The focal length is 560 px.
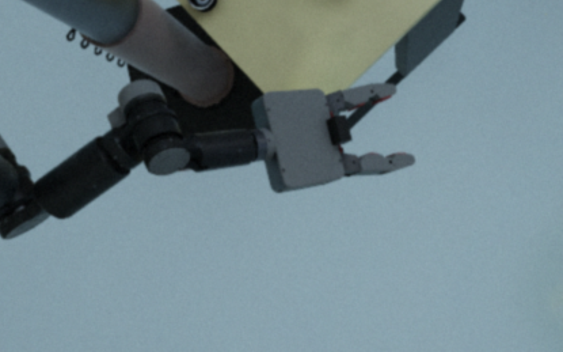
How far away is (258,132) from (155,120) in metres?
0.14

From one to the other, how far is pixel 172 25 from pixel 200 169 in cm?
71.3

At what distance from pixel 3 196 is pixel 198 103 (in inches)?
43.07

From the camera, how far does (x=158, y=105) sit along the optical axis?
74.9 centimetres

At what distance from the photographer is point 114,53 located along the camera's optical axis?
4.116 ft

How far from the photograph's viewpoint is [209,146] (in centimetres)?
74.1

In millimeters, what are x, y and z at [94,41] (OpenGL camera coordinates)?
(-395, 284, -1216)

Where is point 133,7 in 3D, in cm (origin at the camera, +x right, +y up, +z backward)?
(-30.2, 34.4, -117.6)

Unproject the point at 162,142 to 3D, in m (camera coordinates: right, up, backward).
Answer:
(-0.149, 0.042, -0.711)

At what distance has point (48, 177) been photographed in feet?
2.50

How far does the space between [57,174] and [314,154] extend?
354mm

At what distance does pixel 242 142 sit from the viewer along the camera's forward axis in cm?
76.7

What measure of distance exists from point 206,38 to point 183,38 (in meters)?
0.39

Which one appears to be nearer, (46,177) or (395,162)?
(46,177)

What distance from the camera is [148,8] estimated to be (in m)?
1.22

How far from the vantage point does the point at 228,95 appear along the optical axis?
177.0 cm

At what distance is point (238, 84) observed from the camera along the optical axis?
1.76m

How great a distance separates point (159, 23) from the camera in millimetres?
1273
